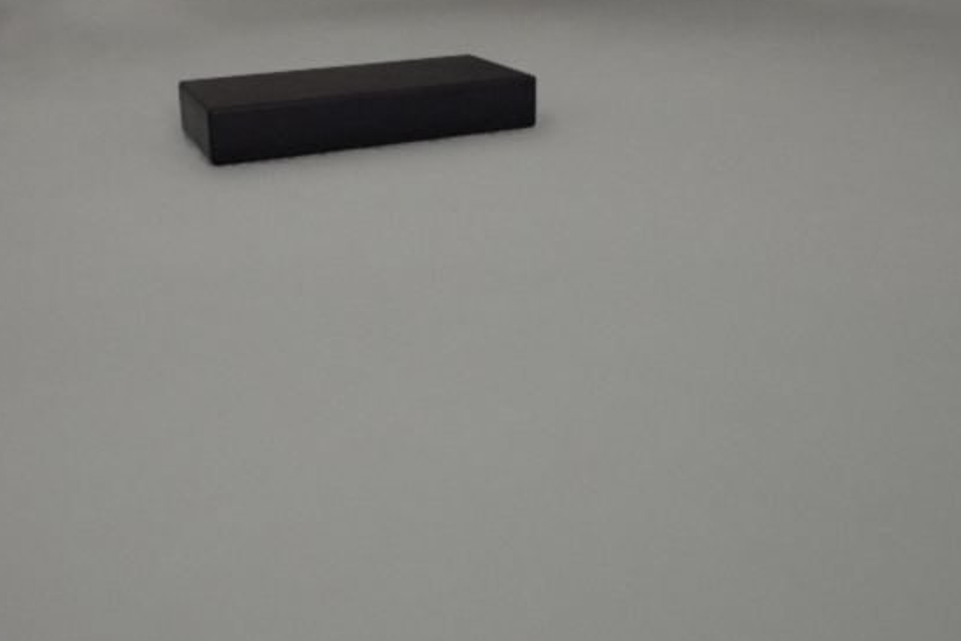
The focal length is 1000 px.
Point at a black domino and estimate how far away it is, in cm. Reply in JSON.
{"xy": [466, 85], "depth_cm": 12.9}
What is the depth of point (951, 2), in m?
0.25
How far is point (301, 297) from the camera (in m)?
0.08
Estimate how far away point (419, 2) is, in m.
0.28
